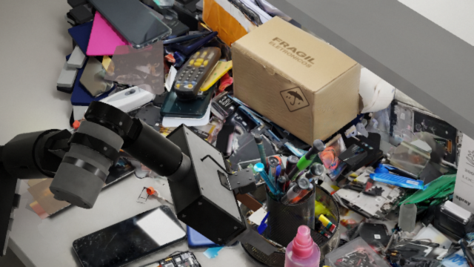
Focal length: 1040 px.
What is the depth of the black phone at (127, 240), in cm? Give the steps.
Real size ≈ 15.9 cm
Opposite edges: (80, 259), (178, 221)
Apparent size = √((178 - 80)² + (259 - 221)²) = 105 px
Depth = focal length · real size / apparent size = 1040 · 15.9 / 105 = 157.5 cm
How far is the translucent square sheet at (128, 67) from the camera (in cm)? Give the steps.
Real size ≈ 9.3 cm
Opposite edges: (107, 68), (163, 67)
Apparent size = √((163 - 107)² + (68 - 67)²) = 56 px
Depth = focal length · real size / apparent size = 1040 · 9.3 / 56 = 172.7 cm
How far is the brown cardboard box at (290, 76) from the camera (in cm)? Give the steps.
Real size ≈ 22.4 cm
Opposite edges: (235, 41), (355, 117)
Apparent size = √((355 - 235)² + (117 - 41)²) = 142 px
Depth = focal length · real size / apparent size = 1040 · 22.4 / 142 = 164.1 cm
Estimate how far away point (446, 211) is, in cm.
153.1
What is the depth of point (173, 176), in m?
1.298
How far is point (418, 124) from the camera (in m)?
1.640
